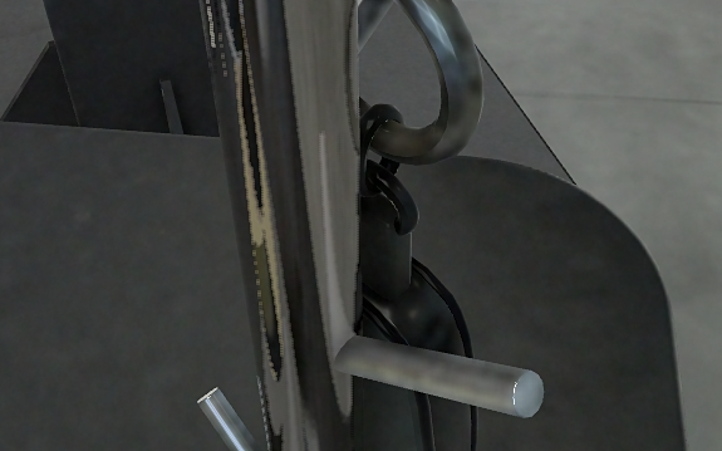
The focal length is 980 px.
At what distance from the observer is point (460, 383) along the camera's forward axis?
0.131m

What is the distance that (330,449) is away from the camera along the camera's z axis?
170 millimetres

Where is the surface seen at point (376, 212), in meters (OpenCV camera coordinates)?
(0.002, -0.002, 0.155)

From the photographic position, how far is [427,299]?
0.168 meters

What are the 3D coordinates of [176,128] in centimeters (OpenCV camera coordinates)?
(-11.7, -6.2, 61.8)

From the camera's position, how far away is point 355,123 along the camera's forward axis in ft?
0.400

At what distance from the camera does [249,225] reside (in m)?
0.130

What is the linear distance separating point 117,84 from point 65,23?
5.7 cm

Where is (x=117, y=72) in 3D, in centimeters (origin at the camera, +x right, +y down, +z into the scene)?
(-15.2, -9.6, 60.3)

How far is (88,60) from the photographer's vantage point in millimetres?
589

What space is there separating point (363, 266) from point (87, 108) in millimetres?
489

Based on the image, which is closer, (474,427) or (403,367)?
(403,367)

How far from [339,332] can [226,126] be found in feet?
0.139

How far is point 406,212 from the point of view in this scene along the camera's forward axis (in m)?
0.149

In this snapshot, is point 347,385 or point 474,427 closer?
point 347,385

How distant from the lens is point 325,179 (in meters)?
0.122

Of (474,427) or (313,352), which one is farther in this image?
(474,427)

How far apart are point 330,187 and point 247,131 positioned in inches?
0.56

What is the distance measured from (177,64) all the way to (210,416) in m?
0.426

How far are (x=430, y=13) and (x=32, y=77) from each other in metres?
0.586

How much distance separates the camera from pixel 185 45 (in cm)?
60.7
